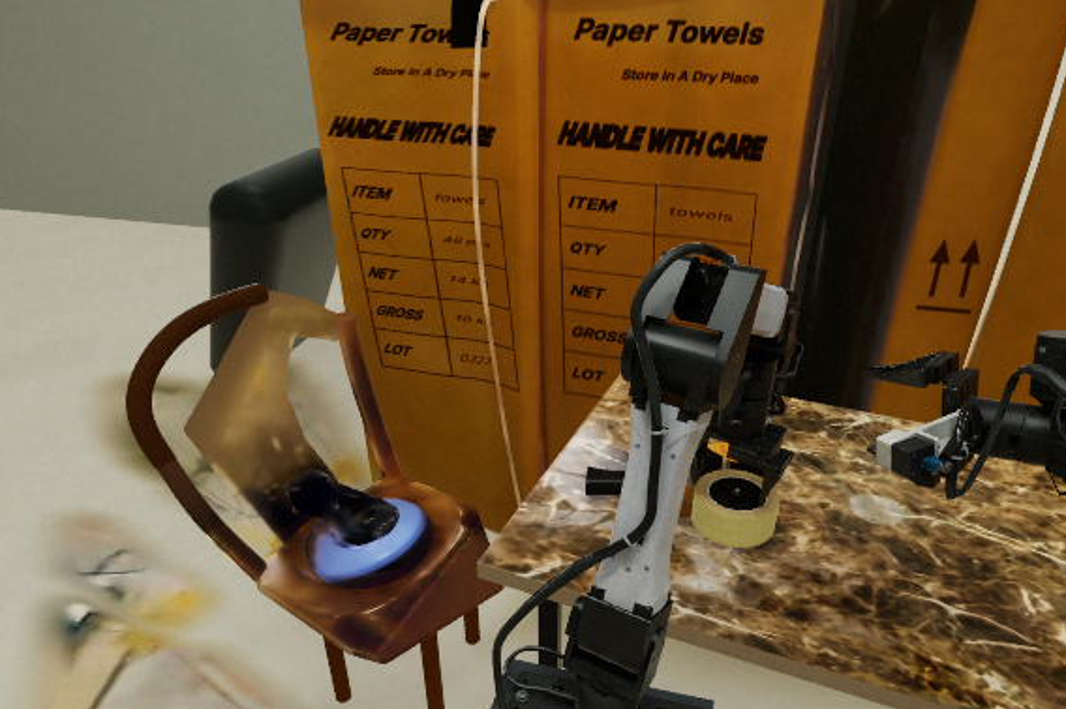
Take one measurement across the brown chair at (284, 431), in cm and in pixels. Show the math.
Physical size ≈ 81.9 cm
Endpoints: (193, 306), (439, 646)
Apparent size = √((439 - 193)² + (646 - 306)²) = 420 px
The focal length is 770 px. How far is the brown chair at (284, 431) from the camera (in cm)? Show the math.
Depth = focal length · physical size / apparent size = 770 · 81.9 / 420 = 150.2 cm
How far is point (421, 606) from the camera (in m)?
1.392
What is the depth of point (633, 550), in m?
0.688
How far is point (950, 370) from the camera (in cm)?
78.2
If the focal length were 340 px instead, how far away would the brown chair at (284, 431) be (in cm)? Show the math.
Depth = focal length · physical size / apparent size = 340 · 81.9 / 420 = 66.3 cm
